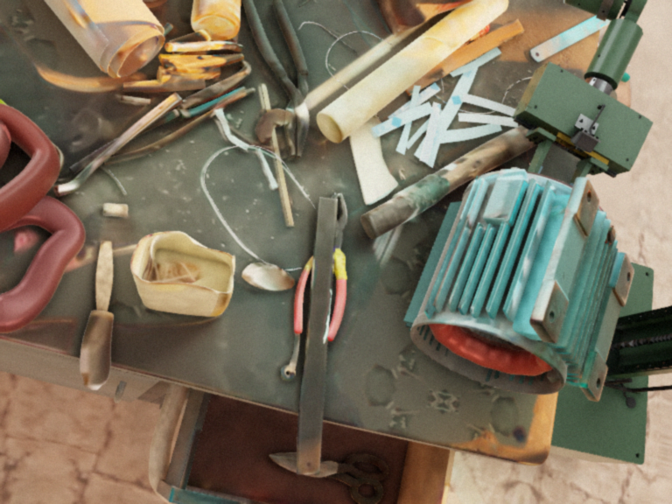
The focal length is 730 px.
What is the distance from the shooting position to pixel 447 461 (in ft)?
3.246

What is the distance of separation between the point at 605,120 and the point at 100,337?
2.124 ft

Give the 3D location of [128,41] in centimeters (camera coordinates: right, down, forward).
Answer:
(-22.7, -23.0, 80.2)

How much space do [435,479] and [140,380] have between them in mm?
422

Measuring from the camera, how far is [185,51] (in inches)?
34.28

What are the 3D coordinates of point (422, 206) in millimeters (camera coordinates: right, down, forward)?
(108, -57, 922)

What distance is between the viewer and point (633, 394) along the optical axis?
1.843m

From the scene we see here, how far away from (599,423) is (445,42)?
118.9 centimetres

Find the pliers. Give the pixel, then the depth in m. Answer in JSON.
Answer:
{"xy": [297, 98], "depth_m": 0.925}

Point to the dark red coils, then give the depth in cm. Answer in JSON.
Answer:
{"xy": [25, 135], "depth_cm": 77.8}

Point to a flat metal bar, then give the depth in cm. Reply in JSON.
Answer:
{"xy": [319, 288], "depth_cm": 87.9}

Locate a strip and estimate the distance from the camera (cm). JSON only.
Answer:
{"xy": [492, 54], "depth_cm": 105.3}

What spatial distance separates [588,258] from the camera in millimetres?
788

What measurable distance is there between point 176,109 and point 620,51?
55.1cm

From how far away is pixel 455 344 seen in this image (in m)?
0.874

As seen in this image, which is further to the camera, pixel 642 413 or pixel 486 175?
pixel 642 413

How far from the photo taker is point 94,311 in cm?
78.8

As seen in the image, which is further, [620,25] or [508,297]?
[620,25]

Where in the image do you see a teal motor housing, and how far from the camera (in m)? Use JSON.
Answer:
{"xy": [505, 289], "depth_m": 0.766}

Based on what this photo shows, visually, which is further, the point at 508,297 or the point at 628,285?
the point at 628,285

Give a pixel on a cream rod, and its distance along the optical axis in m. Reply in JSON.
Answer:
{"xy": [415, 58], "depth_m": 0.947}

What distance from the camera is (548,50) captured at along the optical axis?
3.570 ft

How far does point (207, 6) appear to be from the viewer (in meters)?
0.871
